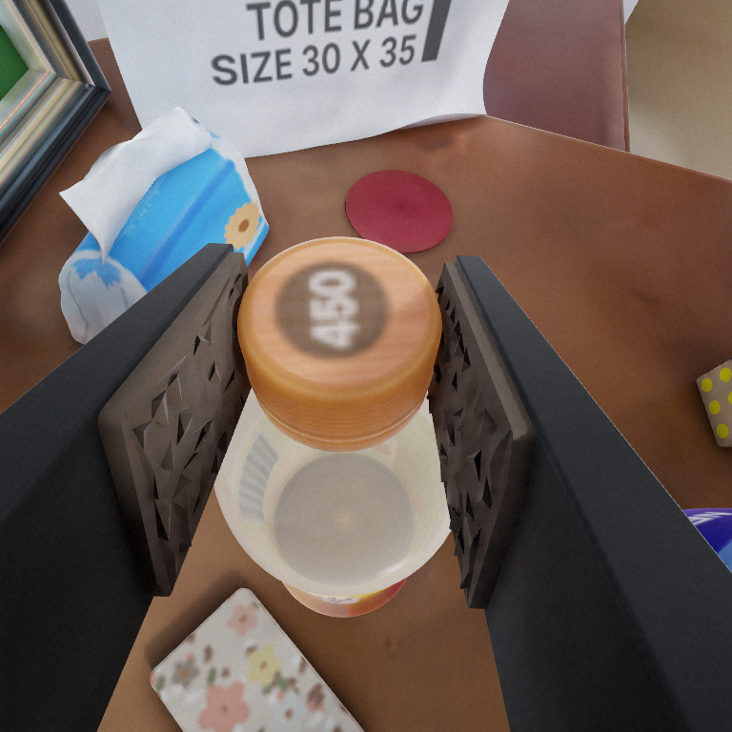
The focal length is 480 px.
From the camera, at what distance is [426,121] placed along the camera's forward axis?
18.23 inches

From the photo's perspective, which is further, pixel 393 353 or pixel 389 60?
pixel 389 60

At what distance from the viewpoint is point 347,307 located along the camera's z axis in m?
0.071

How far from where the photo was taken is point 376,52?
1.260ft

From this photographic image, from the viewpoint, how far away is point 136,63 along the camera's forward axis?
334 mm

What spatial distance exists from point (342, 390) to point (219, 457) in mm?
20

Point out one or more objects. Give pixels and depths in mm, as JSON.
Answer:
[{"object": "red round coaster", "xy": [420, 205], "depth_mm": 418}]

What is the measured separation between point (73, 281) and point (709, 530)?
1.089ft

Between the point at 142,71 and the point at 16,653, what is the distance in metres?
0.406

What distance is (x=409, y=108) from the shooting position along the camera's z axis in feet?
1.447

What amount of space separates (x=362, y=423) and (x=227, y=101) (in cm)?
38.9

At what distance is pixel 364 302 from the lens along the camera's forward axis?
72 millimetres

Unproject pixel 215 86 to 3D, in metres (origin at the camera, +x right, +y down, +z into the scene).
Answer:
(-0.113, -0.211, 0.363)

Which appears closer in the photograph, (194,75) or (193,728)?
(193,728)

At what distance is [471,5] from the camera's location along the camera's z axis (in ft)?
1.262

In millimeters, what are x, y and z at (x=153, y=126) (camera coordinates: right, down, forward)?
(-116, -131, 262)

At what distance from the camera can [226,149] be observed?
31.3 centimetres

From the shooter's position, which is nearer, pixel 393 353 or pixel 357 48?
pixel 393 353
